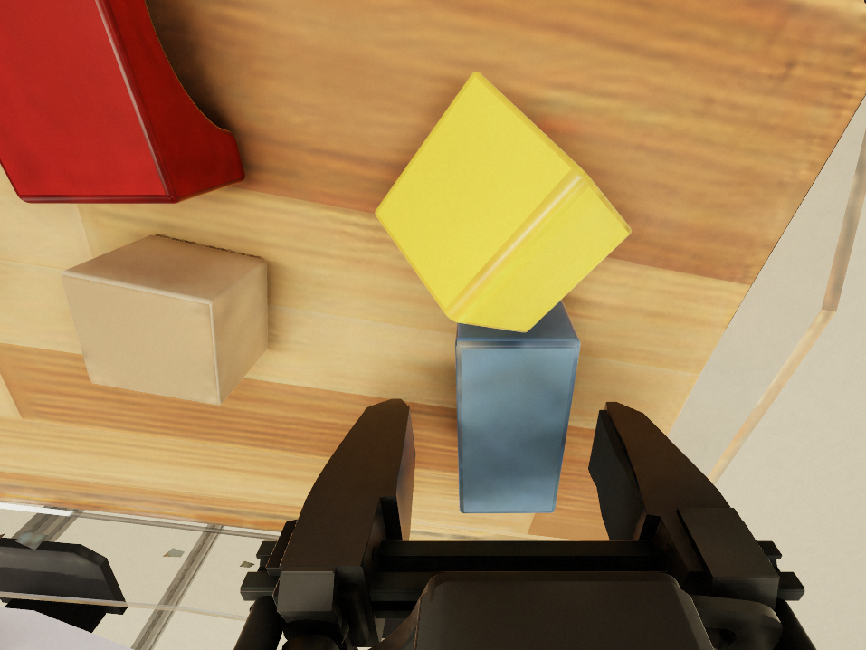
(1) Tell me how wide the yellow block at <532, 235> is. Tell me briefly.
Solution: The yellow block at <532, 235> is roughly 3.8 centimetres across.
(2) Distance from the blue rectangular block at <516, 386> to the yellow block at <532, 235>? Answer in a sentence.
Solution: Between the yellow block at <532, 235> and the blue rectangular block at <516, 386>, the distance is 4.7 centimetres.
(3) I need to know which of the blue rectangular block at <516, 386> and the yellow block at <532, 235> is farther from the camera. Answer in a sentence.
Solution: Between the yellow block at <532, 235> and the blue rectangular block at <516, 386>, the one that lies farther from the camera is the blue rectangular block.
